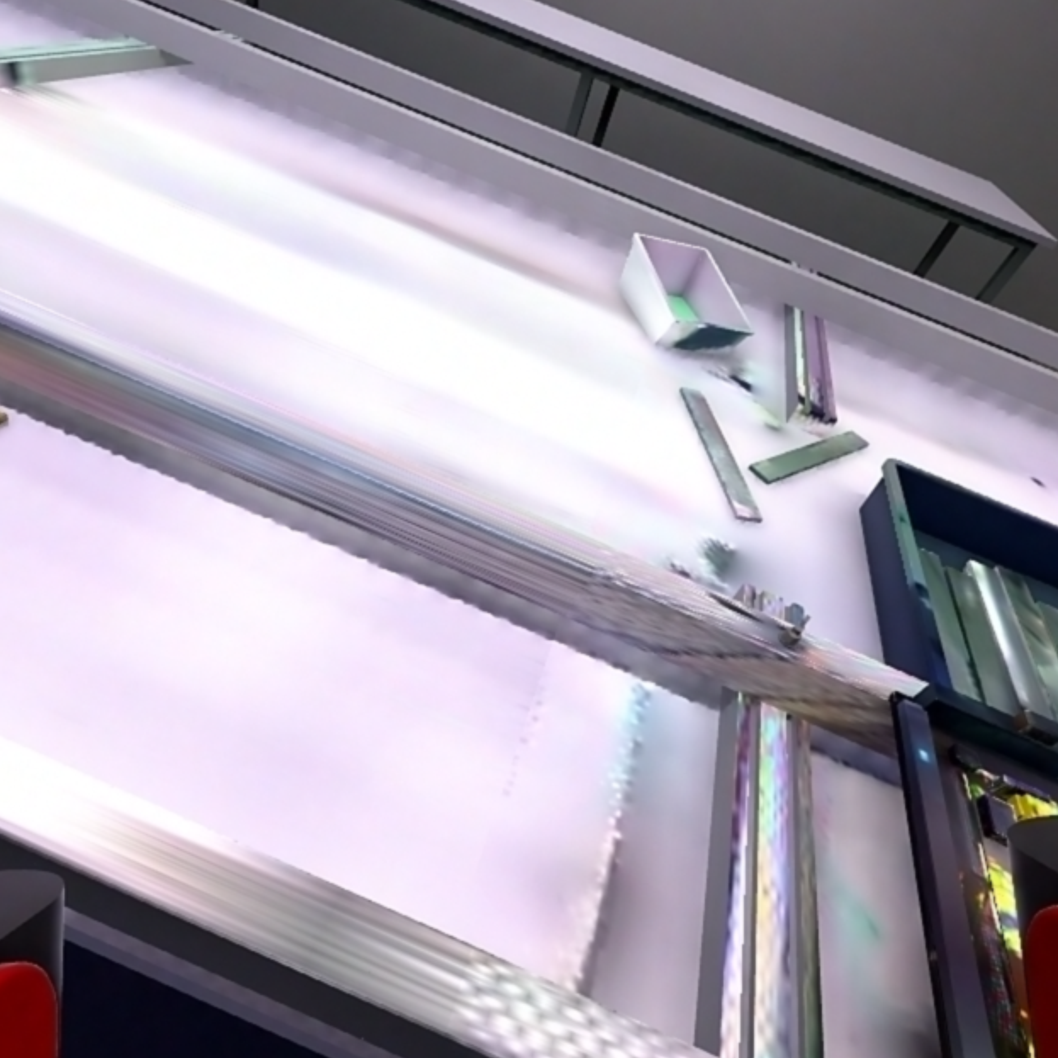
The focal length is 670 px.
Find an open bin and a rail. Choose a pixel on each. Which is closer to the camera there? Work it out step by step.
Open bin: at (671, 275), depth ~ 84.3 cm
Rail: at (724, 656), depth ~ 37.5 cm
Depths: 37.5 < 84.3
Answer: rail
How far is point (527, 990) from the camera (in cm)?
21.6
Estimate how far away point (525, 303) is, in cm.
73.4
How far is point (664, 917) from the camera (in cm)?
31.0
